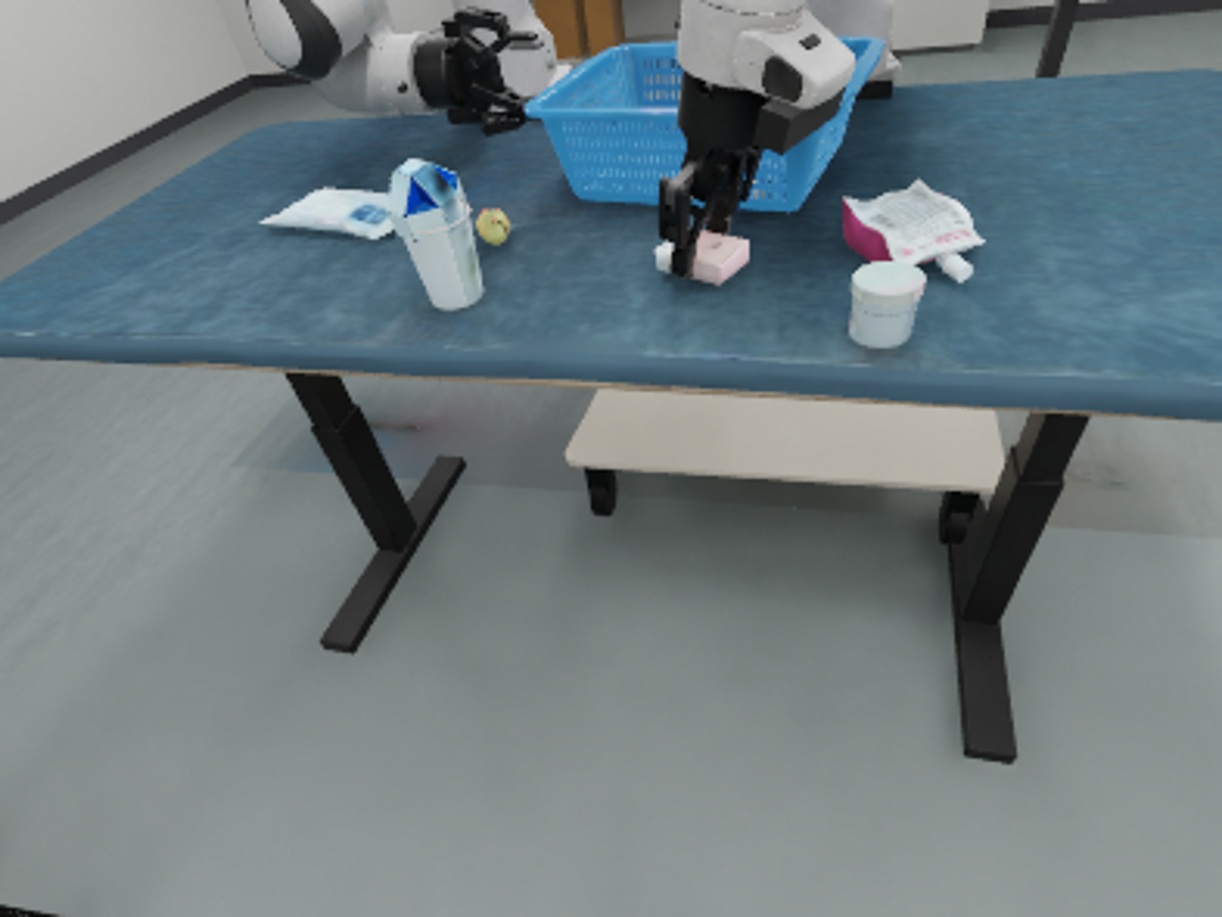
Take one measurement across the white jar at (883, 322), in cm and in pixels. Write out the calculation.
Real size ≈ 4.9 cm
Edges: (848, 321), (914, 324)
Apparent size = √((914 − 848)² + (324 − 321)²) = 66 px
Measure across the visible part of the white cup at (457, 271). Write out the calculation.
Real size ≈ 7.9 cm
Edges: (438, 227), (472, 303)
Apparent size = √((472 − 438)² + (303 − 227)²) = 83 px
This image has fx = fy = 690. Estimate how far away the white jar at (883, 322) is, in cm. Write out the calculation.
Depth = focal length × real size ÷ apparent size = 690 × 4.9 ÷ 66 = 51.2 cm
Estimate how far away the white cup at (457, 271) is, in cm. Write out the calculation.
Depth = focal length × real size ÷ apparent size = 690 × 7.9 ÷ 83 = 65.7 cm
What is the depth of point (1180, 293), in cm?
55.3
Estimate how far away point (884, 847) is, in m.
0.990
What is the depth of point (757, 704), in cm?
116.6
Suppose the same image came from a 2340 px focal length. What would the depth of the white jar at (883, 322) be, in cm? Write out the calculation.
Depth = focal length × real size ÷ apparent size = 2340 × 4.9 ÷ 66 = 173.7 cm
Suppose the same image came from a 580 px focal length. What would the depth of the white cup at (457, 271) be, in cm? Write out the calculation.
Depth = focal length × real size ÷ apparent size = 580 × 7.9 ÷ 83 = 55.2 cm
